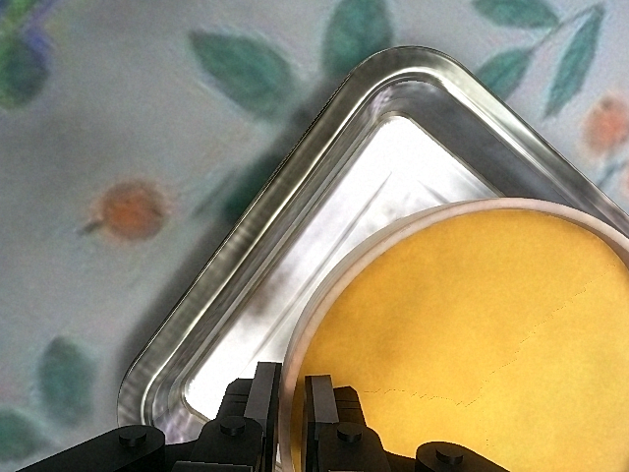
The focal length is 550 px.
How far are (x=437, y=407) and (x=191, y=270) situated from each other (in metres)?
0.099

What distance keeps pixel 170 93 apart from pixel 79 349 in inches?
3.88

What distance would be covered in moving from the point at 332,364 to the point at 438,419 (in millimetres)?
40

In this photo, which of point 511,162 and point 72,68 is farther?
point 511,162

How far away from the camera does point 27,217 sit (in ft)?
0.613

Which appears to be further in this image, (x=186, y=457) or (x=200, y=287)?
(x=200, y=287)

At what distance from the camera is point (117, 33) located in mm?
182

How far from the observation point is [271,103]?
200 mm

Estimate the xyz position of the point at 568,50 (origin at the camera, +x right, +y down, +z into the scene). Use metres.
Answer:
(0.099, -0.073, 0.221)

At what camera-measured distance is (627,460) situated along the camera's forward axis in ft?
0.551

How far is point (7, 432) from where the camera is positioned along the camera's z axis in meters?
0.197

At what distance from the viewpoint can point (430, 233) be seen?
0.141m

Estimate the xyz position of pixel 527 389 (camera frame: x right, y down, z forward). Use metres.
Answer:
(0.062, 0.045, 0.163)

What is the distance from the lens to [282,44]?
19.8 centimetres

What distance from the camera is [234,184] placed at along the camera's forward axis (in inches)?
7.93

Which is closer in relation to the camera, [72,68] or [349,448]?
[349,448]

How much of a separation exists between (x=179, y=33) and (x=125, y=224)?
7.0 centimetres
